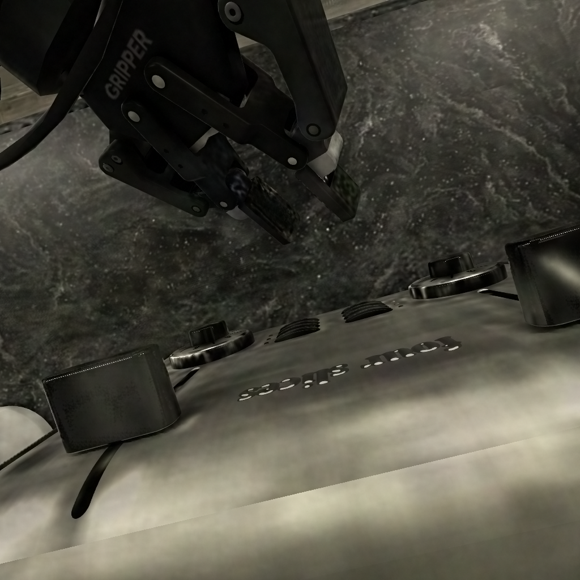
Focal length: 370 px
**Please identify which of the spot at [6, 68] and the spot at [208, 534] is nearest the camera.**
spot at [208, 534]

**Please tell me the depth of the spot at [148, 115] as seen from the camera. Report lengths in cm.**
15.0

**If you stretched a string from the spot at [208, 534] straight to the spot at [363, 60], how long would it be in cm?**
26.5

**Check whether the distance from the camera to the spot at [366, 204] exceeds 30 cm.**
Nope.

